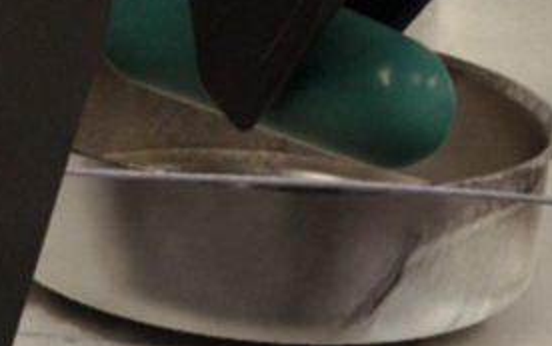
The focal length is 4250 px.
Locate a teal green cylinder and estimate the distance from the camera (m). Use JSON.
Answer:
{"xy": [353, 65], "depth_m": 0.690}

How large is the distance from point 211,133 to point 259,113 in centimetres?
5.5

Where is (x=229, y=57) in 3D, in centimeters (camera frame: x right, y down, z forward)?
(-0.8, -1.9, 69.8)

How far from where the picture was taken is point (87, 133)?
2.431 ft

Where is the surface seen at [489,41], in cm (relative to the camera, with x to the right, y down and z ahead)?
(4.4, -2.8, 88.7)

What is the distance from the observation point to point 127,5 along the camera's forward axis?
71.6 centimetres

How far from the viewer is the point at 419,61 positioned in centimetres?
68.9

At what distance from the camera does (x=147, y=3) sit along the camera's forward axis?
0.71 m

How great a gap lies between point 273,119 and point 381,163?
22 mm

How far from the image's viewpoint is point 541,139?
0.71m

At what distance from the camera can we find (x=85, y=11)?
0.40 meters

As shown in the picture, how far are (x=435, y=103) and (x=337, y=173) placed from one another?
67 mm

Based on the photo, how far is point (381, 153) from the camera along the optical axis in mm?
689

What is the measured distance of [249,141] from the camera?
2.473 feet
